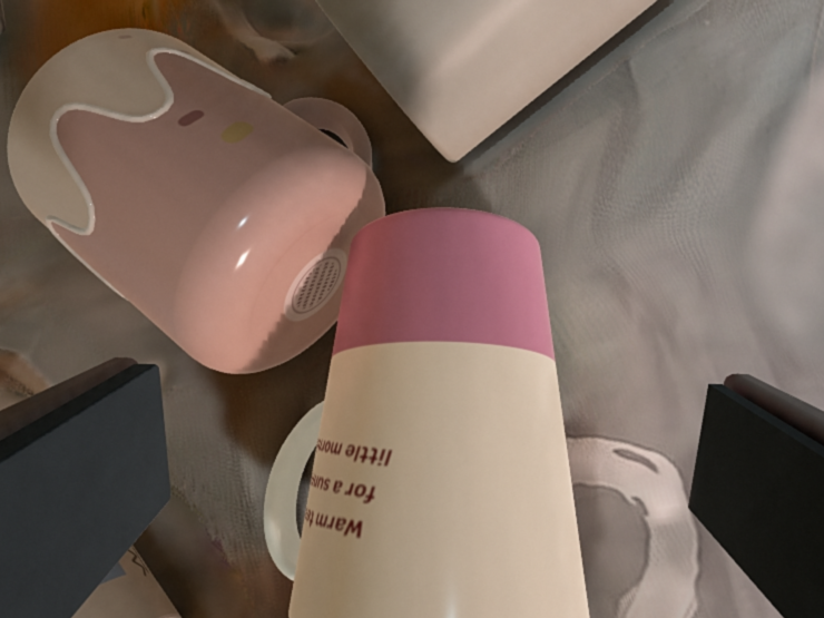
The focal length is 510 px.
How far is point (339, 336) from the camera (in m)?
0.147
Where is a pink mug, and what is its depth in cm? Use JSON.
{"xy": [239, 282], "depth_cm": 13.3}
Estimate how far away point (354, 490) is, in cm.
12.1
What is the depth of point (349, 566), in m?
0.115
